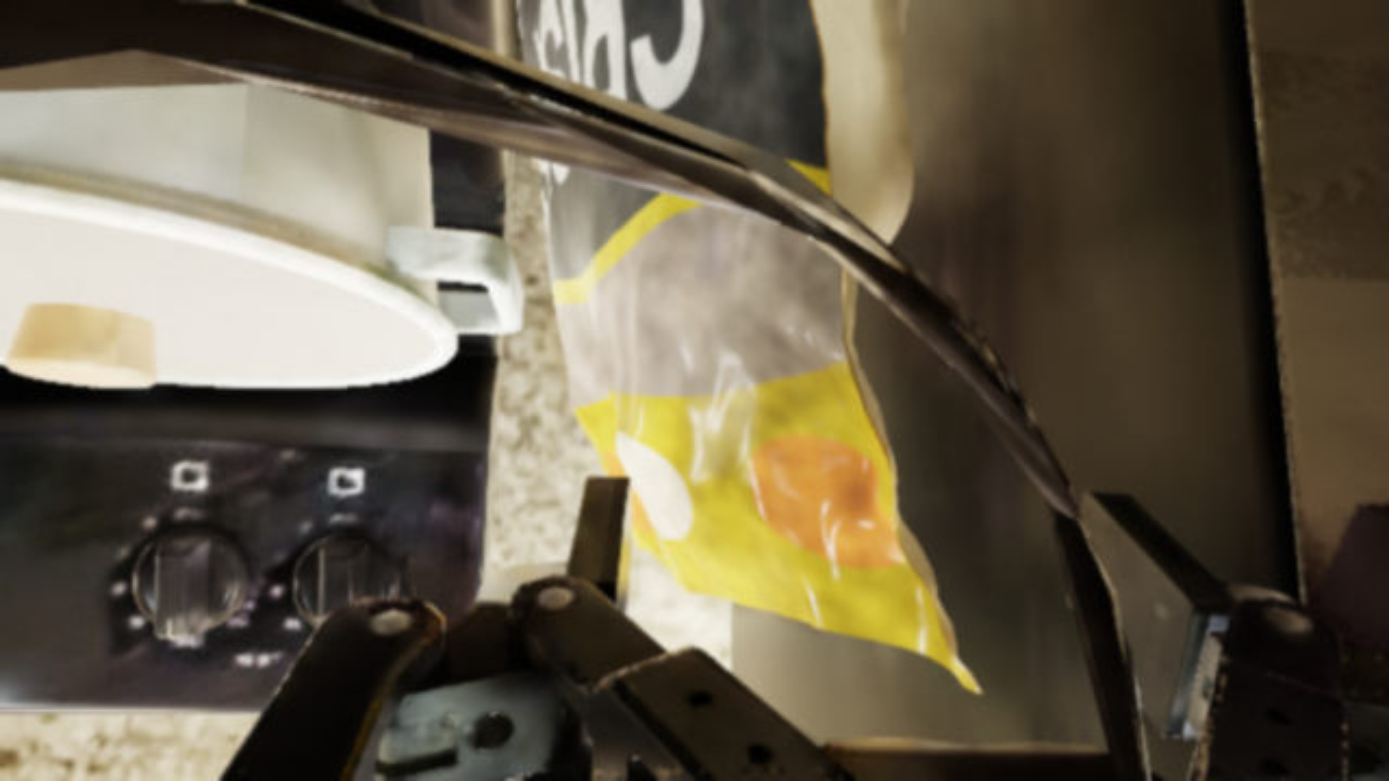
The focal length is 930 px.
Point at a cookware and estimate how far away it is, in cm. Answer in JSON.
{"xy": [228, 317], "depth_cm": 31.8}
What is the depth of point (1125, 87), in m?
0.202
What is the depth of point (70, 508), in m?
0.449
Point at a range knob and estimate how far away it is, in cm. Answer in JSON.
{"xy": [213, 573], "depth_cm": 45.0}
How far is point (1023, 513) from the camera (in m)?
0.234
